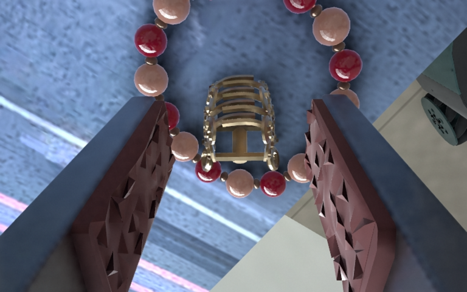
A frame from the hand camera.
1. Distance from the jaw tips to the gold hair clip @ (x=239, y=137) along the approach axis?
1.1 centimeters
2. what move, relative to the hand itself, reaches the spot at (x=150, y=75)
2.1 centimeters to the left, 1.0 centimeters up, 1.0 centimeters forward
3. fingers to the spot at (x=235, y=90) how far
1.0 centimeters
4. How far does the TCP still need to travel forward to reach the level of the spot at (x=335, y=68)?
1.1 centimeters
